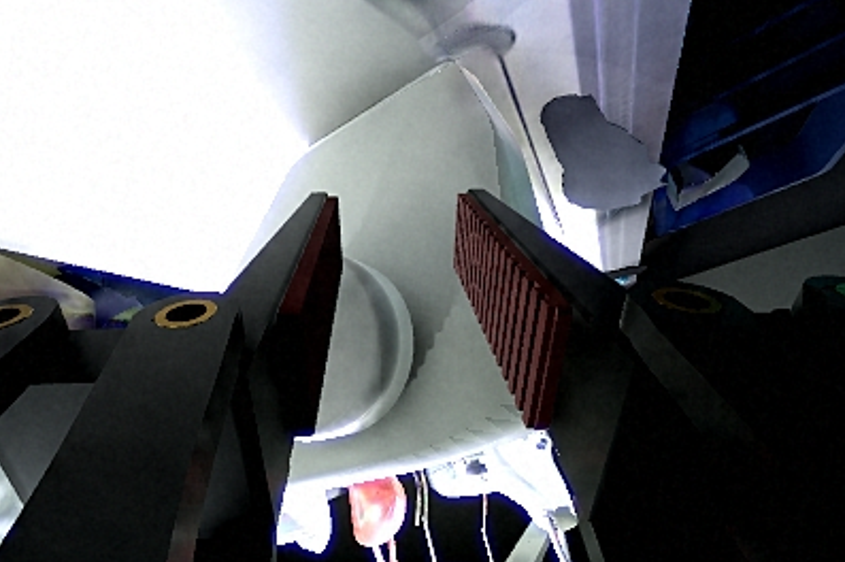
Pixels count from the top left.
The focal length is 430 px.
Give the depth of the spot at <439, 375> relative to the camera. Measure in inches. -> 6.3
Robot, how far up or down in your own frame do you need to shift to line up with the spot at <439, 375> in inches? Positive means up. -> -2.3
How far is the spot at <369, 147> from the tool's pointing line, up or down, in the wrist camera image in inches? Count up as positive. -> 0.2
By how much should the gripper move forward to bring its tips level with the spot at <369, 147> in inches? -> 6.1
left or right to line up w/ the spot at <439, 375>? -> right
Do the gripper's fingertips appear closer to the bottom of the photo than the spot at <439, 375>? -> no
